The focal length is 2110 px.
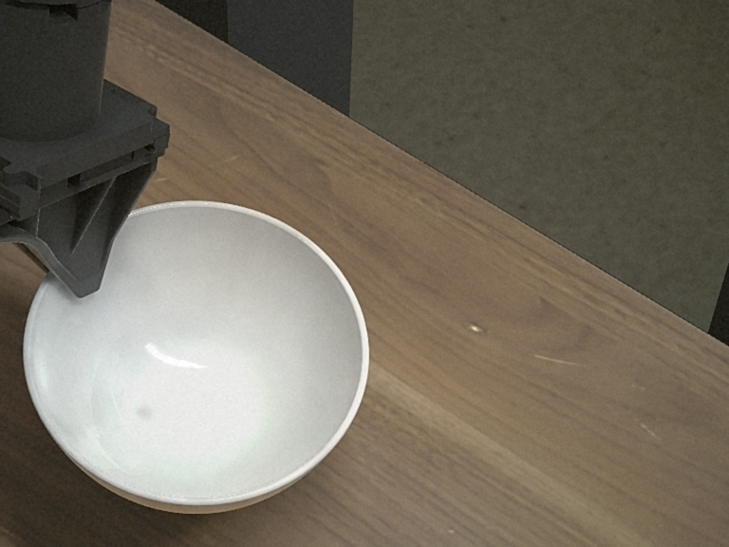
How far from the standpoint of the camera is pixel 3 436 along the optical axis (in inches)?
36.70

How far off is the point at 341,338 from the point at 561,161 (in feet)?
4.190

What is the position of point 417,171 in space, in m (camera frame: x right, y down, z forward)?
(0.026, -0.049, 1.025)

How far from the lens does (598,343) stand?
3.184 ft

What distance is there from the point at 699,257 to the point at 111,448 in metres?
1.270

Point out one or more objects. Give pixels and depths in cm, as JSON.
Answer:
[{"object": "white bowl", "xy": [191, 405], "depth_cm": 91.1}]

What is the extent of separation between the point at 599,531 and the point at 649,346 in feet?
0.331

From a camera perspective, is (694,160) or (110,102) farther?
(694,160)

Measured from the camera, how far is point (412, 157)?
1.030 meters

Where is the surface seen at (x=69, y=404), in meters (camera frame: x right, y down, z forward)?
(-0.123, 0.054, 0.882)

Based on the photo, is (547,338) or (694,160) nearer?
(547,338)

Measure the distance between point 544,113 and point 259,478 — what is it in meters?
1.339

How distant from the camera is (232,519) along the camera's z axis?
0.912 metres

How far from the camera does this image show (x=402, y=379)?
3.136 ft

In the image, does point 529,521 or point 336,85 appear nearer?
point 529,521

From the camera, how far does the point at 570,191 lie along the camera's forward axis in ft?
6.953

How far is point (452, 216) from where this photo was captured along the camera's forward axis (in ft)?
3.313

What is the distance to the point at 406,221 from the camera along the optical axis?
100.7 centimetres
